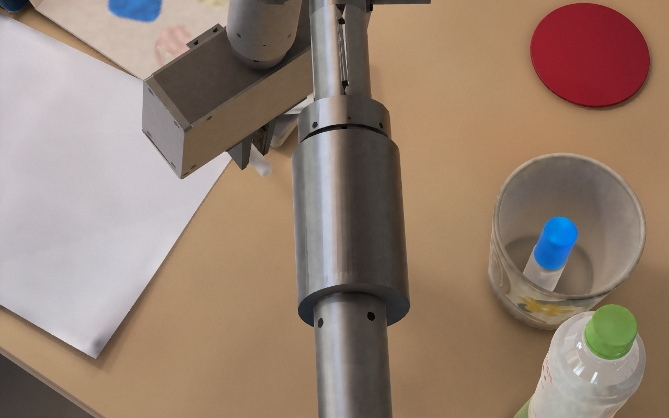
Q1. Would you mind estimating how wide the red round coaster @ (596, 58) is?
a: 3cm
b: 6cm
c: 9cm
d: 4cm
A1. c

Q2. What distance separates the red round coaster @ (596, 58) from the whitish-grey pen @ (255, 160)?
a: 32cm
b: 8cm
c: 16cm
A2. a

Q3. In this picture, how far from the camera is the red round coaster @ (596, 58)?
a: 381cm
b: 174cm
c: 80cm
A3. b

